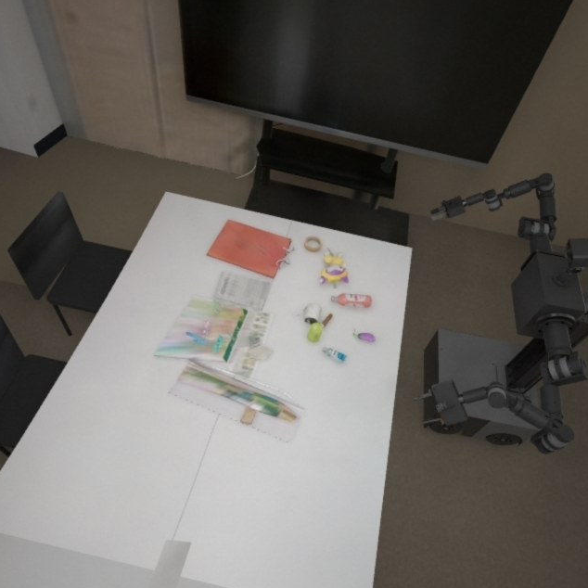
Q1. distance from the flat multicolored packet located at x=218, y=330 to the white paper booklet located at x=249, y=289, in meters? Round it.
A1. 0.3 m.

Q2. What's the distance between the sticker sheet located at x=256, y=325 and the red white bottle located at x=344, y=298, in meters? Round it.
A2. 0.5 m.

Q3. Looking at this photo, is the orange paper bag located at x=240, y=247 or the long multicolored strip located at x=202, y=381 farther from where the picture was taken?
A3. The orange paper bag.

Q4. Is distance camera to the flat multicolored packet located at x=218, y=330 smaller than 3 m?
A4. Yes.

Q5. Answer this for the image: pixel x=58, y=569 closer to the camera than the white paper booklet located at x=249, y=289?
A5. Yes.

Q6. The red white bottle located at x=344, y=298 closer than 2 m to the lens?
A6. No.

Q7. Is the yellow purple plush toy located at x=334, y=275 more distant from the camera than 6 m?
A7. No.

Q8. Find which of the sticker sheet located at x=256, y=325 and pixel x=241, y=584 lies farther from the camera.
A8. The sticker sheet located at x=256, y=325.

